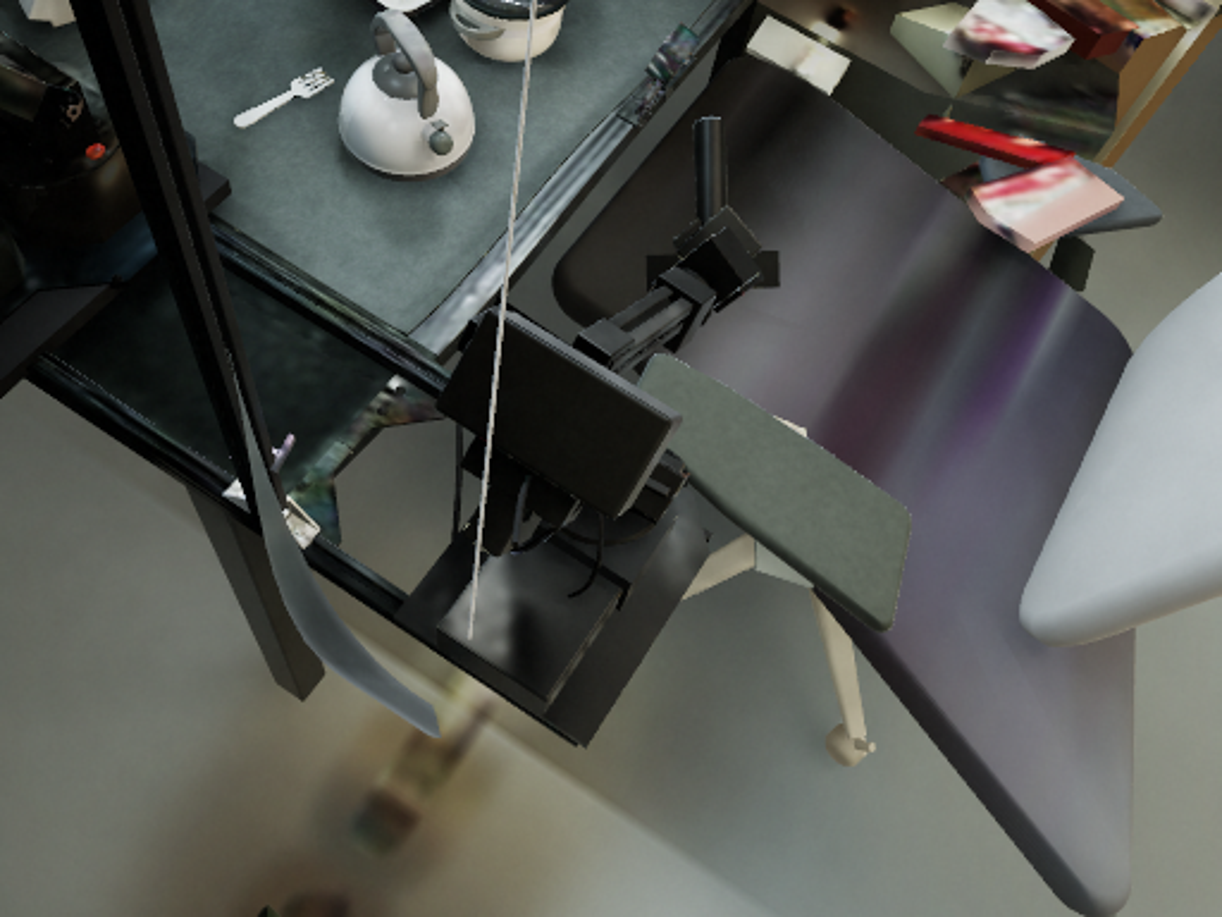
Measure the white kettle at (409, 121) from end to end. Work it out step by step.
True size ≈ 11.9 cm
Edge pixels: (360, 64), (451, 170)
Apparent size = √((451 − 360)² + (170 − 64)²) = 140 px
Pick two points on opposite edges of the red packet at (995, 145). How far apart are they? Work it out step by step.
True size ≈ 16.7 cm
Edge pixels: (919, 126), (1054, 161)
Apparent size = √((1054 − 919)² + (161 − 126)²) = 139 px
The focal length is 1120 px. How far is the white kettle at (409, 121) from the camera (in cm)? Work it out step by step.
Depth = focal length × true size ÷ apparent size = 1120 × 11.9 ÷ 140 = 95.2 cm
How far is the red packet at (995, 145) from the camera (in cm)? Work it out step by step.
Depth = focal length × true size ÷ apparent size = 1120 × 16.7 ÷ 139 = 134.6 cm
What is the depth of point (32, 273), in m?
0.882
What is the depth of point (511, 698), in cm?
79.1
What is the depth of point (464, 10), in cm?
105.5
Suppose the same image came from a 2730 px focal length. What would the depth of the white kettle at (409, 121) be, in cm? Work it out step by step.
Depth = focal length × true size ÷ apparent size = 2730 × 11.9 ÷ 140 = 232.1 cm
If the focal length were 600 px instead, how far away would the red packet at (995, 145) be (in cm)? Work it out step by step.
Depth = focal length × true size ÷ apparent size = 600 × 16.7 ÷ 139 = 72.1 cm
